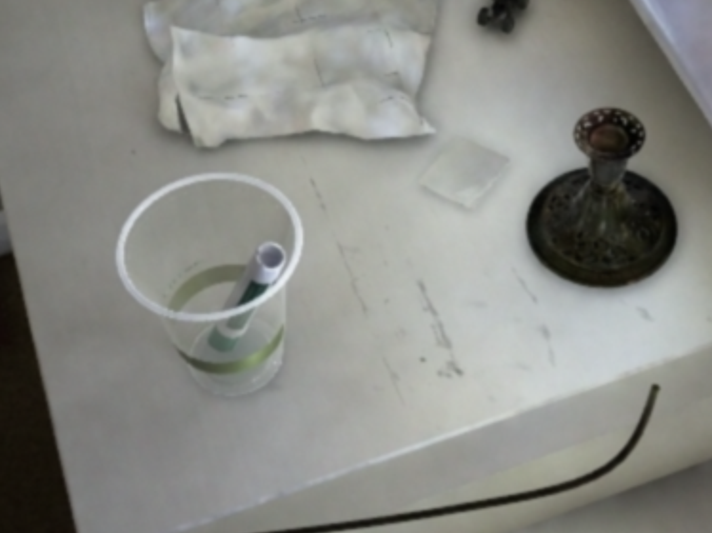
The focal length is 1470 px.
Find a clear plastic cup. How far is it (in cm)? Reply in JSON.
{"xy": [238, 349], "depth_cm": 78.7}
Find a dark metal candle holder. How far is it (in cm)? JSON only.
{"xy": [612, 149], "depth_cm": 87.9}
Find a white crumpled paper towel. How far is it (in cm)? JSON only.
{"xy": [349, 101], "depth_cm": 96.0}
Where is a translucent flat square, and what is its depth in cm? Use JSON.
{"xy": [474, 166], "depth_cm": 94.6}
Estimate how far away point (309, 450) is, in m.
0.81
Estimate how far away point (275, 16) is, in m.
1.02
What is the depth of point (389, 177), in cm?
94.0
